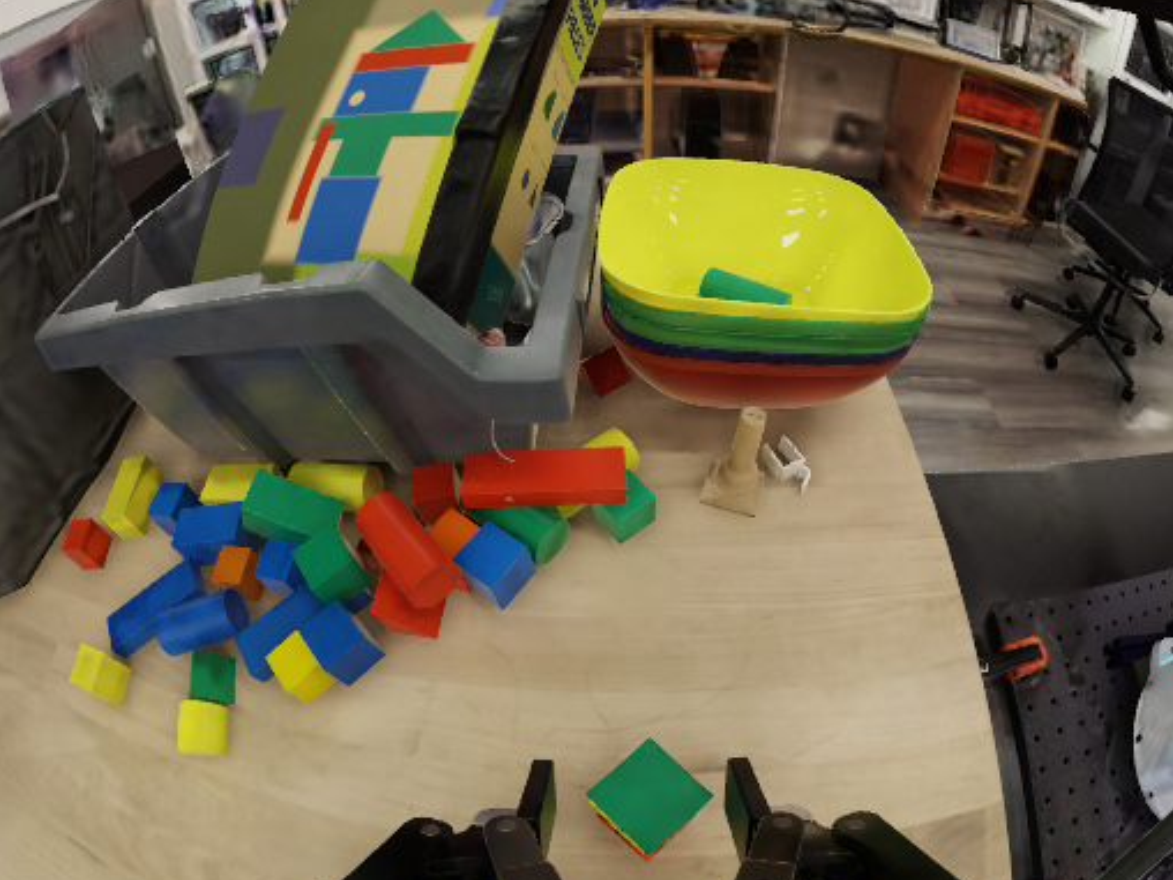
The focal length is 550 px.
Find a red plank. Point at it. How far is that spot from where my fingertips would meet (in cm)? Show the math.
Where the fingertips would meet: pixel (640, 780), depth: about 15.9 cm
Red plank: pixel (495, 476), depth: about 28.8 cm
Forward = object depth - fingertip depth = 28.8 - 15.9 = 12.9 cm
Right of the fingertips: about -7.4 cm
Down from the fingertips: about -9.3 cm
Total distance = sqrt(forward^2 + right^2 + down^2) = sqrt(12.9^2 + (-7.4)^2 + (-9.3)^2) = 17.5 cm
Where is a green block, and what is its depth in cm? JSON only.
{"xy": [652, 802], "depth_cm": 14.7}
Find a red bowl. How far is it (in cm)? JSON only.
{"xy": [716, 386], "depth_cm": 30.6}
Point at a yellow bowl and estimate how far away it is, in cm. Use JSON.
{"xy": [751, 236], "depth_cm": 40.7}
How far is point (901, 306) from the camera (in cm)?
30.0
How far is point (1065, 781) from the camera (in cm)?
25.6
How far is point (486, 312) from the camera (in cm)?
31.0
